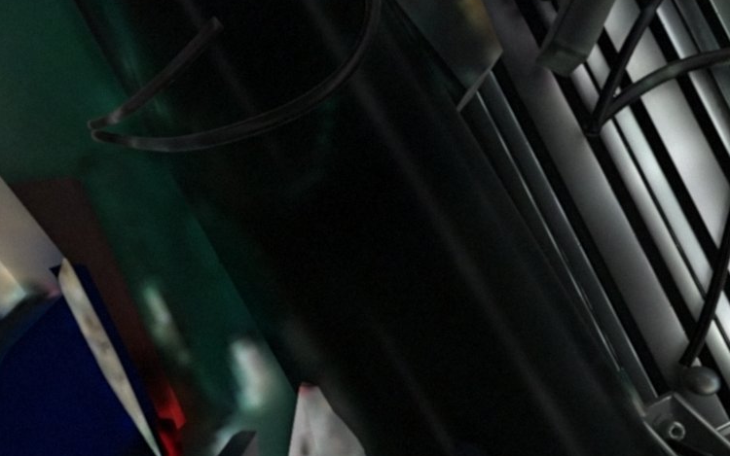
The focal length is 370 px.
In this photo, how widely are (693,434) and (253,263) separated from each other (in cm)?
25.4

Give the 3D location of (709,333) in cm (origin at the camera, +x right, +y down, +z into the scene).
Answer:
(19.2, 6.2, 21.0)

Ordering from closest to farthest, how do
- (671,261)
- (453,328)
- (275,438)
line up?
(453,328) < (275,438) < (671,261)

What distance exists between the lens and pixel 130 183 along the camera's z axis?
20.8 cm

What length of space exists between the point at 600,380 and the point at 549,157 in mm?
122

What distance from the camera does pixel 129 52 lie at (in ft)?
0.635

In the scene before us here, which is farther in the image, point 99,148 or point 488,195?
point 99,148

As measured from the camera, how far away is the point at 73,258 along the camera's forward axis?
0.193 meters

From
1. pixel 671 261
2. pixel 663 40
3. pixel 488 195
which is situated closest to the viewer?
pixel 488 195

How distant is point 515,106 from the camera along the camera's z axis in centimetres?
23.1

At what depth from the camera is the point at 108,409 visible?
0.169 m

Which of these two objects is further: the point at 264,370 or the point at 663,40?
the point at 663,40

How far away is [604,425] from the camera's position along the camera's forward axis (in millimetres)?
150

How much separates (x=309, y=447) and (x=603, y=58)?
268 millimetres

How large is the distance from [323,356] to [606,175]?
19.4 cm

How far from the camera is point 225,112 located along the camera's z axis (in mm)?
160

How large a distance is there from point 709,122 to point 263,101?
0.245 meters

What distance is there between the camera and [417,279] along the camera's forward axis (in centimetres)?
14.6

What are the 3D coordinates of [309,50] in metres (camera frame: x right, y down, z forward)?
(-0.023, -0.068, 0.156)

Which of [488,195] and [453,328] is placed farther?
[488,195]

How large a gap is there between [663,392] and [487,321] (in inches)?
6.05

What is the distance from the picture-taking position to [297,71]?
0.154 metres

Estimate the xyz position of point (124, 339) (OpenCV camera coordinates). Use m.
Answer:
(-0.129, 0.062, 0.188)
